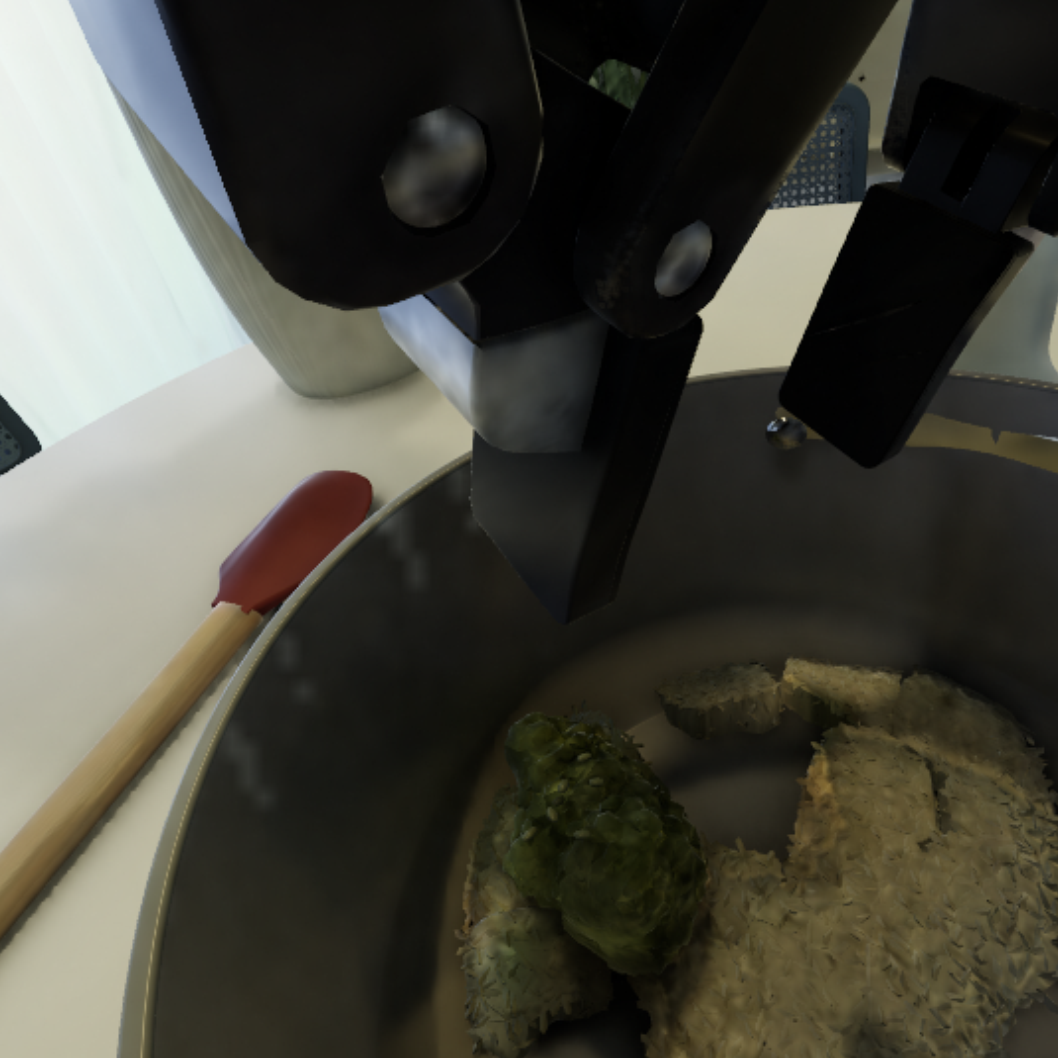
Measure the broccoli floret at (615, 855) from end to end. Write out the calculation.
Real span ≈ 5.8 cm
Opposite edges: (510, 769), (693, 919)
Span in the image = √((693 − 510)² + (919 − 769)²) = 237 px
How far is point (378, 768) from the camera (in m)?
0.147
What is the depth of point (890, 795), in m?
0.174
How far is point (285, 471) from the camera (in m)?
0.408
